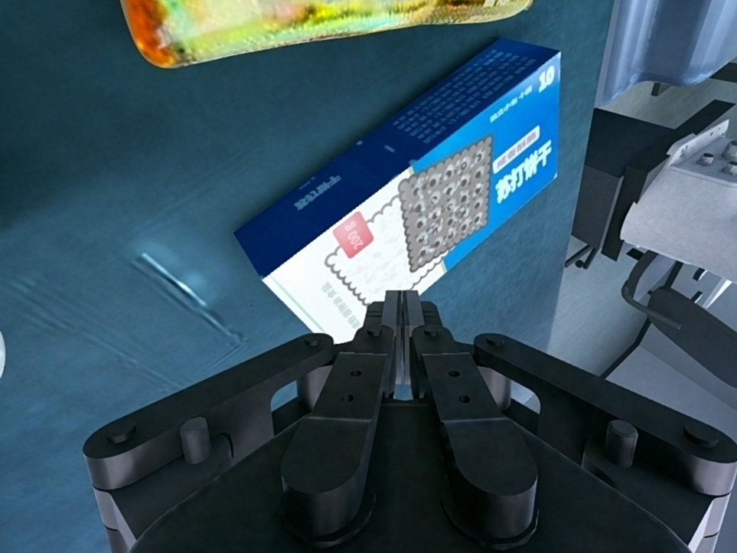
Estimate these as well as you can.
- How far apart are the fingertips and pixel (57, 489)?
(a) 260 millimeters (b) 391 millimeters
- a
- Need the left-right offset of pixel (529, 266) wrt the fingertips.
(a) 166 millimeters left (b) 166 millimeters right
- b
- What's the planar correction from the current tool axis to pixel (441, 93)?
(a) 25 millimeters right; 102 millimeters up (b) 25 millimeters right; 102 millimeters down (c) 25 millimeters left; 102 millimeters down (d) 25 millimeters left; 102 millimeters up
- a
- Tell me the along-axis distance from the gripper's tips to pixel (441, 93).
(a) 199 millimeters (b) 105 millimeters
- b
